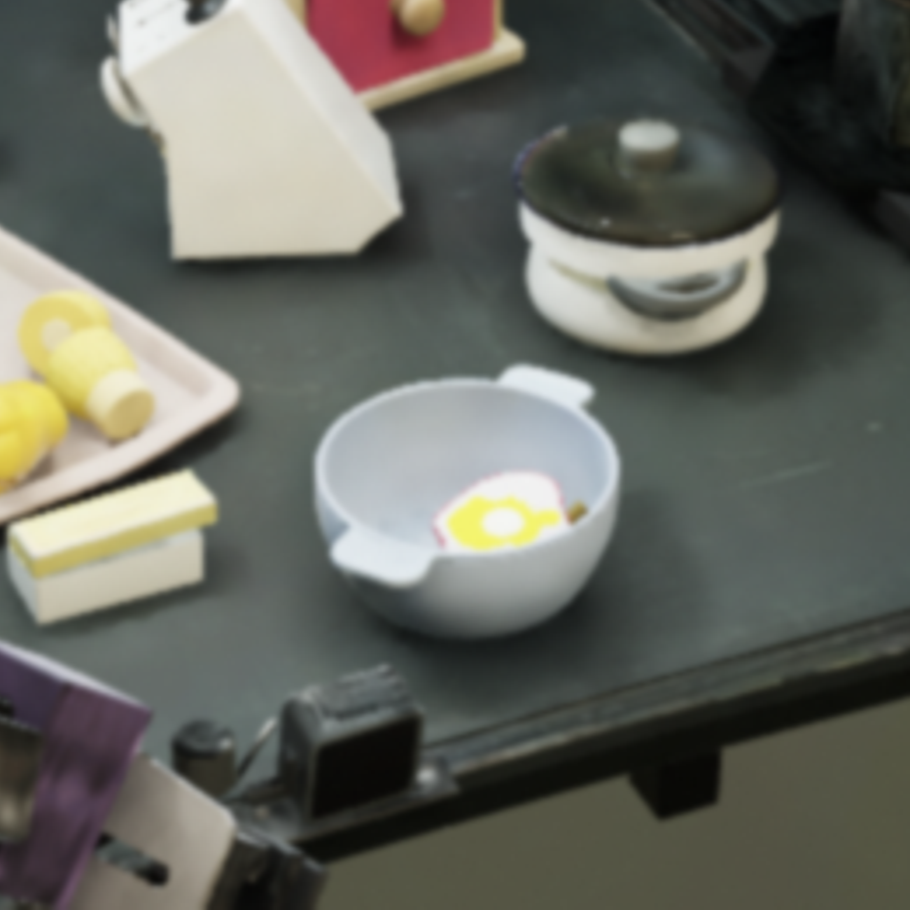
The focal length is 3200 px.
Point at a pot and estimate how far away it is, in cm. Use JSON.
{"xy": [418, 449], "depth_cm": 131.4}
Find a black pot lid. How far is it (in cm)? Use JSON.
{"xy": [635, 169], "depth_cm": 142.3}
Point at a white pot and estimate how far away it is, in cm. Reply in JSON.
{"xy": [645, 313], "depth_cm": 140.1}
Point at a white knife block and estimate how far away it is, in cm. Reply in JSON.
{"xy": [253, 187], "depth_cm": 146.9}
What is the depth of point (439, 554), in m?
1.206
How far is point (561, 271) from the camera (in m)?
1.422
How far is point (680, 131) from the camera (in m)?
1.459
